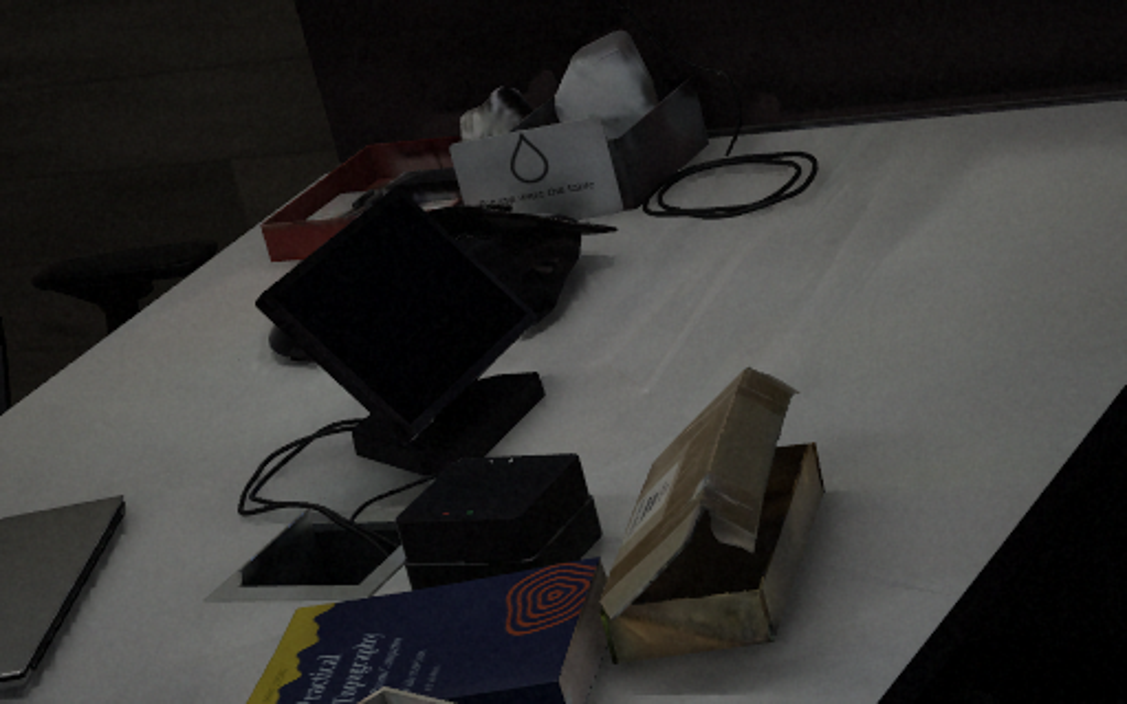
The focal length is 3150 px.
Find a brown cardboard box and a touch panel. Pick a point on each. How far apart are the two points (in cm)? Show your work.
Brown cardboard box: pixel (718, 551), depth ≈ 238.5 cm
Touch panel: pixel (425, 350), depth ≈ 270.3 cm
Offset in the image plane ≈ 28.0 cm
Depth offset = 270.3 - 238.5 = 31.8 cm
Distance = √(offset in the image plane² + depth offset²) = √(28.0² + 31.8²) = 42.4 cm
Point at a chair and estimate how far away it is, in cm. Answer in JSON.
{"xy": [133, 273], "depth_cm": 365.2}
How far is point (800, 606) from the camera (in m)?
2.268
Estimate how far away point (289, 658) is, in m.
2.294
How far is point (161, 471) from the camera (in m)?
2.865
